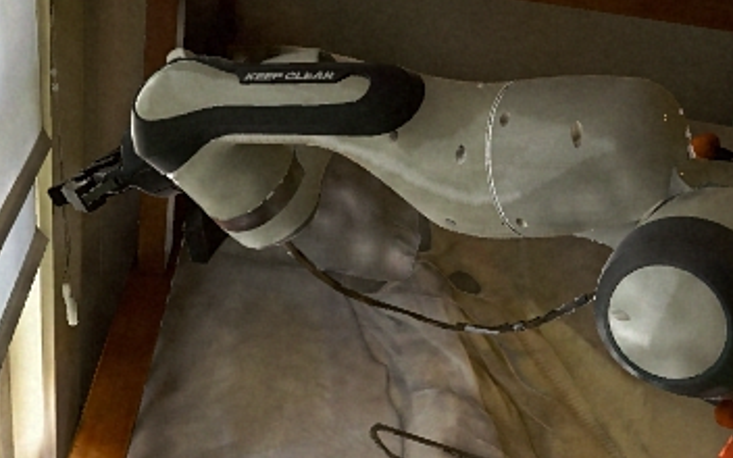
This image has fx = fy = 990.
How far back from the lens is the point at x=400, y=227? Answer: 1.72 m
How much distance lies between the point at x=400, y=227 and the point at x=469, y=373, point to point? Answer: 0.33 m
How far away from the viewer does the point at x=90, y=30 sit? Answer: 1.32 m
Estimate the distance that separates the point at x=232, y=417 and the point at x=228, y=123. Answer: 0.75 m
